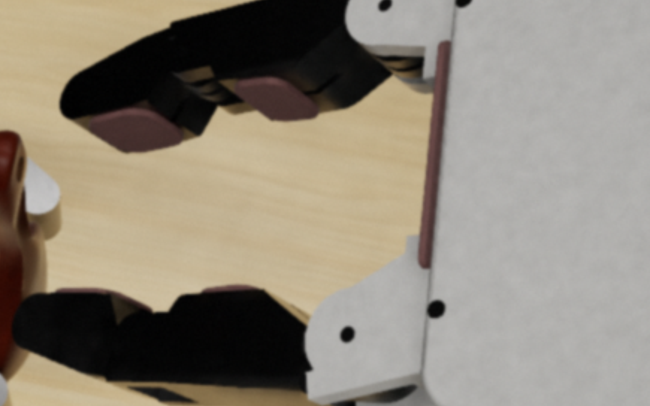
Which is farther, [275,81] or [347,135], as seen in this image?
[347,135]

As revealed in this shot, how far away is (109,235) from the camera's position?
2.721ft

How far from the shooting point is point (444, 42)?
0.358 m

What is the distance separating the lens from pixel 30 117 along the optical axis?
0.853 m

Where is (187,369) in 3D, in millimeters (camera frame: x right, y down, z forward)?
(-43, 52, 367)

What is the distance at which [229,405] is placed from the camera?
0.391 m

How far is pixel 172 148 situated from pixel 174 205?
0.044m

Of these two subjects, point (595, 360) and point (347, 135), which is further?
point (347, 135)

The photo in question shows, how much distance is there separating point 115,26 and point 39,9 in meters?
0.060

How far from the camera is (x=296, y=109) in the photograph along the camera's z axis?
41.5cm

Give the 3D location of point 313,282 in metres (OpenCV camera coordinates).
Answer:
(-0.009, 0.056, 0.840)

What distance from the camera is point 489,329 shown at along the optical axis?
1.041 feet

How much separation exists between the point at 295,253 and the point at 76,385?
0.180 metres

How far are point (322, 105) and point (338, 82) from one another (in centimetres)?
1.2

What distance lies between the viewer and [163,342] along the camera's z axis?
376 mm

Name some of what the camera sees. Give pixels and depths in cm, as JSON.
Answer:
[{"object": "brown wooden utensil", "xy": [14, 242], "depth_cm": 45.3}]

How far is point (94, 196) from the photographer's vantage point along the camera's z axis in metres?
0.838
